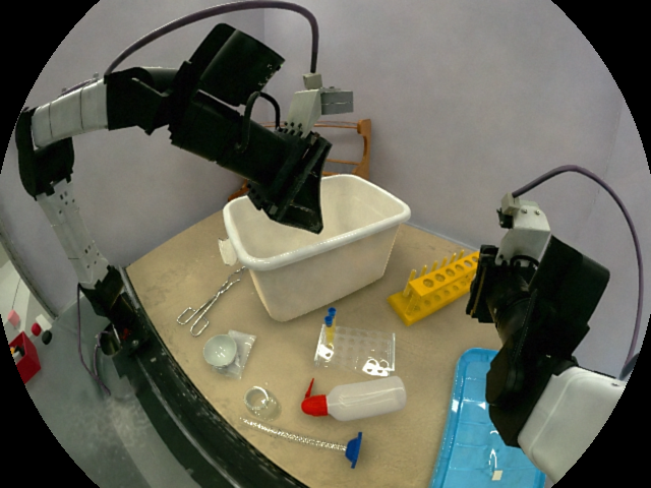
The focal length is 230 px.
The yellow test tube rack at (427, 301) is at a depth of 44.9 centimetres.
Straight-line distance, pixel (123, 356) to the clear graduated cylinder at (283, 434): 37.1 centimetres.
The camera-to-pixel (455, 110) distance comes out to 47.0 centimetres.
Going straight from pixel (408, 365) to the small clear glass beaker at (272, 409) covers 24.1 centimetres.
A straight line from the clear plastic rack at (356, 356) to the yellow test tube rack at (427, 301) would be 21.1 centimetres long.
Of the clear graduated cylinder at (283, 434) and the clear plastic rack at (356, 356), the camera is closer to the clear graduated cylinder.
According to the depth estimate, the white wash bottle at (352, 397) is 26.2 centimetres from the camera.
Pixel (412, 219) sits 72.8 centimetres from the camera.
